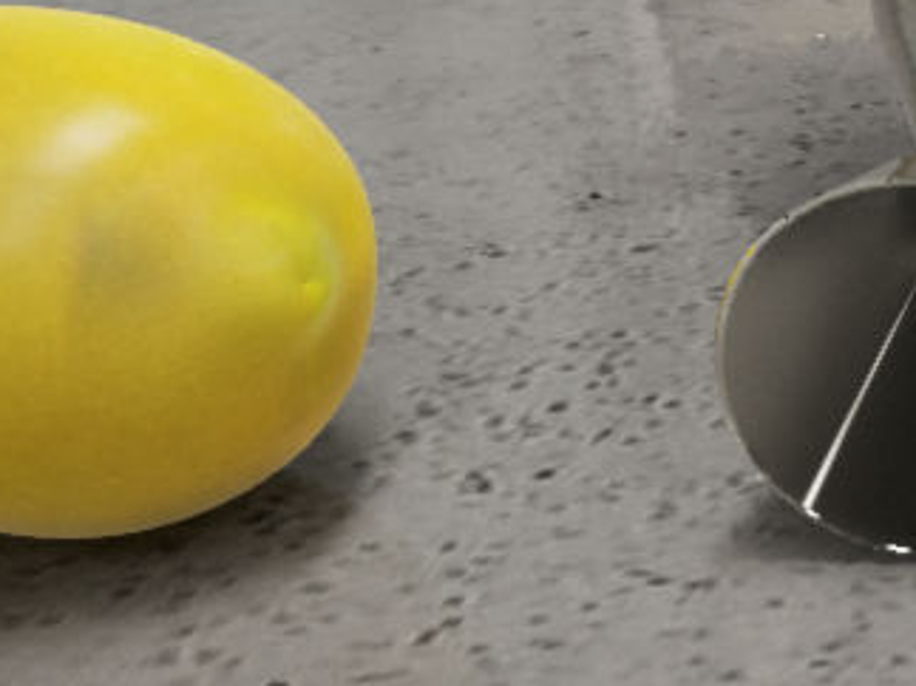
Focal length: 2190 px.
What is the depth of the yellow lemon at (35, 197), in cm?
22.9
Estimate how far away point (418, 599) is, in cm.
22.7
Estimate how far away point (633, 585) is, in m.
0.224
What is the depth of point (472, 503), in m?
0.245
